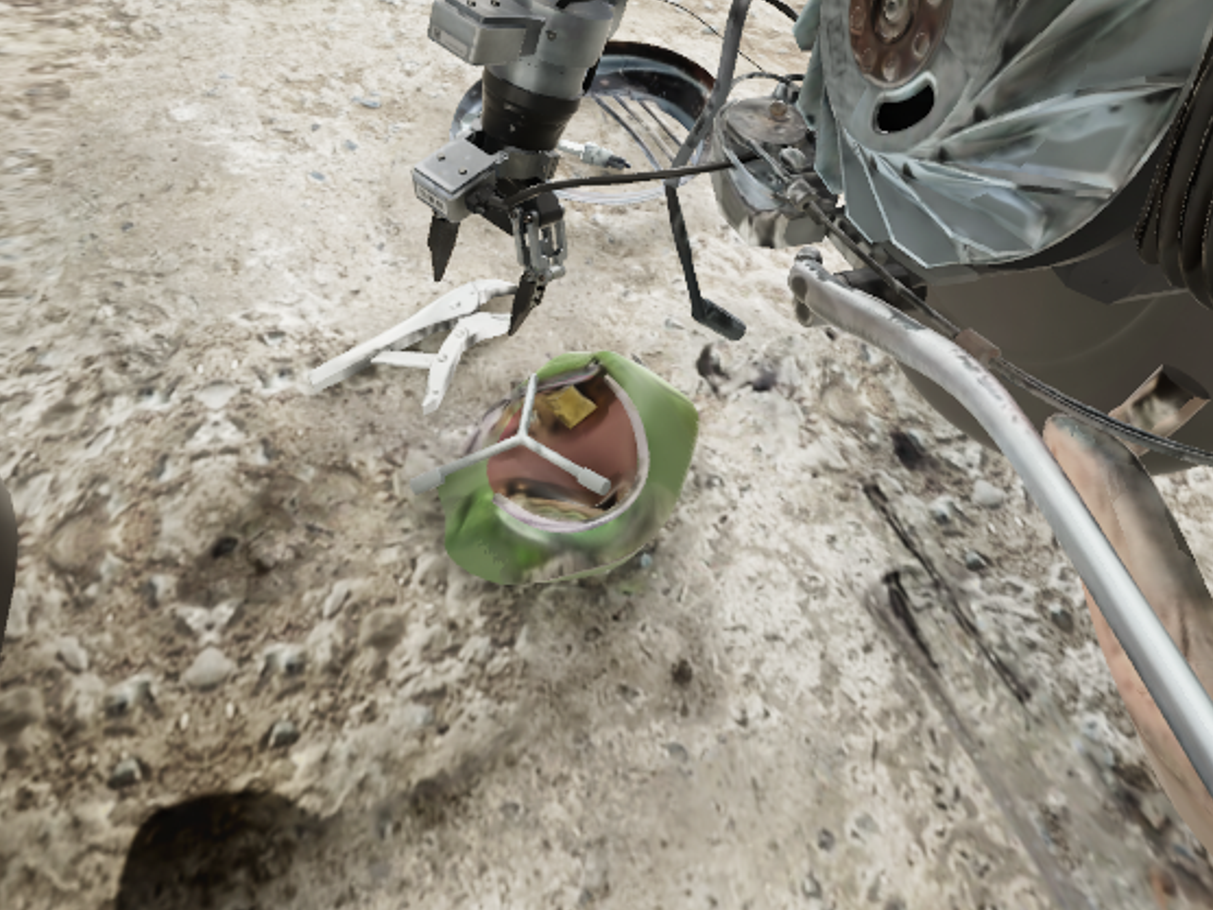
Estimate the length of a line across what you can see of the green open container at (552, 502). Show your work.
Actual size ≈ 18.9 cm
Endpoints: (485, 580), (663, 377)
Size in pixels = sqrt((663 - 485)^2 + (580 - 377)^2) = 270 px
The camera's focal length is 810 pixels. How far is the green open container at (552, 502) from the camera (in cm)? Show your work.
Depth = focal length * actual size / size in pixels = 810 * 18.9 / 270 = 56.7 cm
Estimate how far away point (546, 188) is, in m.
0.495
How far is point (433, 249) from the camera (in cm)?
64.5
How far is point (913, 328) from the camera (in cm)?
32.0
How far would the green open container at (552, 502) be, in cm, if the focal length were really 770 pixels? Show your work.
Depth = focal length * actual size / size in pixels = 770 * 18.9 / 270 = 53.9 cm
